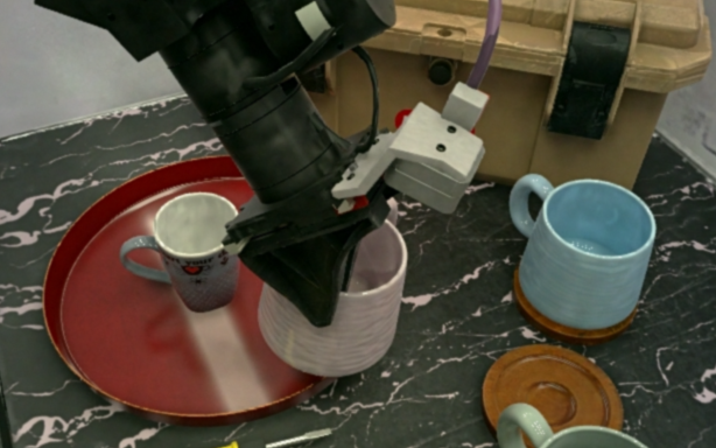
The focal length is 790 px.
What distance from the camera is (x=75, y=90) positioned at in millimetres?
940

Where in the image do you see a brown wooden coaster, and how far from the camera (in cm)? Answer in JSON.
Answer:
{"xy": [526, 309], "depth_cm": 68.9}

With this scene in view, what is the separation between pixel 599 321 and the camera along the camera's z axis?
0.662 metres

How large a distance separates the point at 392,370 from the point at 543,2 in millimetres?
333

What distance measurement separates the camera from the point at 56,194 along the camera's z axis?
0.796 m

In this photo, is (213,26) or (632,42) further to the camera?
(632,42)

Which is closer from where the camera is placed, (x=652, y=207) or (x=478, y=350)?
(x=478, y=350)

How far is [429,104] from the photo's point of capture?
762mm

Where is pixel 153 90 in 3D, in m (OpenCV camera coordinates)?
(-0.255, -0.166, 0.985)

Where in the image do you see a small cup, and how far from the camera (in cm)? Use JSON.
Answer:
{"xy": [185, 223], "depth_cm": 68.1}

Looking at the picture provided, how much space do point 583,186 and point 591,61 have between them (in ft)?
0.344

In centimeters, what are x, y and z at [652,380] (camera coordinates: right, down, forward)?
(24.3, 12.9, 65.5)

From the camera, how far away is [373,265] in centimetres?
60.9

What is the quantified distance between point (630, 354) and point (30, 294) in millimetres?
525

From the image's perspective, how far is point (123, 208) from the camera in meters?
0.774

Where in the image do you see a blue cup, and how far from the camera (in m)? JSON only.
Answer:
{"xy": [570, 254], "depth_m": 0.625}

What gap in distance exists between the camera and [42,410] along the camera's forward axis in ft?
2.040

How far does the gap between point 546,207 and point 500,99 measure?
134 millimetres

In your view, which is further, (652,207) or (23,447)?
(652,207)

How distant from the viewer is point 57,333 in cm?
66.2
